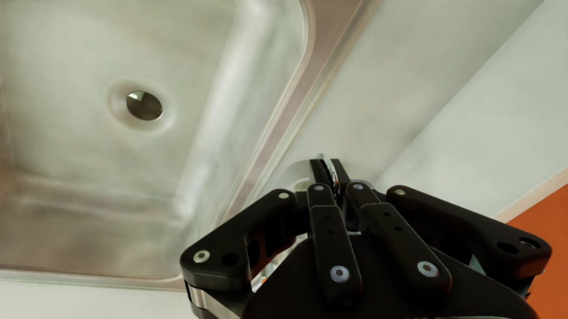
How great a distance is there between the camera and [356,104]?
23.3 cm

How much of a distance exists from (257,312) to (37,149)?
421 mm

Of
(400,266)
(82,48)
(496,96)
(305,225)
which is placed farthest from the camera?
(82,48)

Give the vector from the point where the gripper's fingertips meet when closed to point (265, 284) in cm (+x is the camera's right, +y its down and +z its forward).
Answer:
(-3.2, 3.1, -9.4)

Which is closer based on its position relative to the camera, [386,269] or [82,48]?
[386,269]

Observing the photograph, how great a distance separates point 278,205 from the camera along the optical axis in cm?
11.5

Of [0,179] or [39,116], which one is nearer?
[39,116]

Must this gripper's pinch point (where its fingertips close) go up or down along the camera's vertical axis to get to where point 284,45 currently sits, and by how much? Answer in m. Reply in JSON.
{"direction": "up", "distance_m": 0.113}

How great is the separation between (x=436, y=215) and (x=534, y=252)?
3.0 centimetres

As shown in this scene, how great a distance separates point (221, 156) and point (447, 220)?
300 mm

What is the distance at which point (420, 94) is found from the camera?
23.6 centimetres

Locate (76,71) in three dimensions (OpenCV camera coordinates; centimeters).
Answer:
(-23.1, -9.8, 28.8)

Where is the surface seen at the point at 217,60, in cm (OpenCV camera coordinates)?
(-7.8, -11.5, 30.1)

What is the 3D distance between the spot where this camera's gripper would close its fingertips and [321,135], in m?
0.083

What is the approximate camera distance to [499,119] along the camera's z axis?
20.3 centimetres

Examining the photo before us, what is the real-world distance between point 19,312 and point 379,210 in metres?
0.556

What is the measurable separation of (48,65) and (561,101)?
0.456 metres

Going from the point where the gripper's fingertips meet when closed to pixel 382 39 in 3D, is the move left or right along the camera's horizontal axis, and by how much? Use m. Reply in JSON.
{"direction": "right", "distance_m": 0.049}

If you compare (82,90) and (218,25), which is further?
(82,90)

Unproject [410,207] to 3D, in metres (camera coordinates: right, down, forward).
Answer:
(0.057, 0.022, 0.116)

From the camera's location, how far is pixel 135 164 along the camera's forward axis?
0.380 meters

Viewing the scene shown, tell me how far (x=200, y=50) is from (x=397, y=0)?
206 mm

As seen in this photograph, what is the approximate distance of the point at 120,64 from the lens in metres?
0.290

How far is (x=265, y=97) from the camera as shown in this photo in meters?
0.254

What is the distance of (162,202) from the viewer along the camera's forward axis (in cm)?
43.6

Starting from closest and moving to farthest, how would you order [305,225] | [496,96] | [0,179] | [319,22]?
[305,225] < [319,22] < [496,96] < [0,179]

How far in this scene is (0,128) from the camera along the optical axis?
31.6 centimetres
